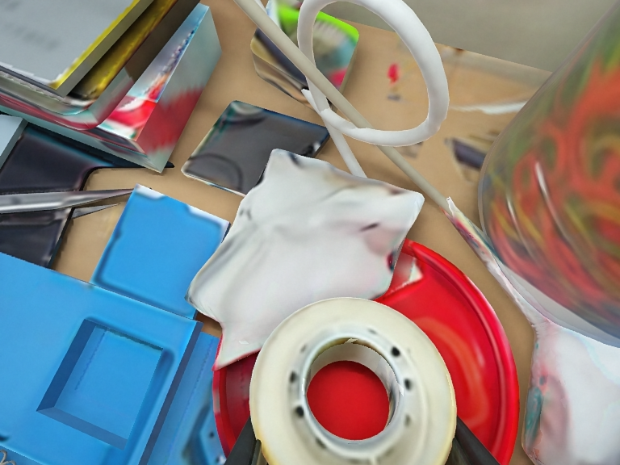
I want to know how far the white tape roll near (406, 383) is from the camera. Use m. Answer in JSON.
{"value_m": 0.100}

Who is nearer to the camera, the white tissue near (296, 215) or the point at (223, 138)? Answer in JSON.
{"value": "white tissue near (296, 215)"}

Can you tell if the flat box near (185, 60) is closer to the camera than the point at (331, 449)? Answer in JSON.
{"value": false}

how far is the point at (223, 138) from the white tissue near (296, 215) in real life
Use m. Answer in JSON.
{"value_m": 0.054}

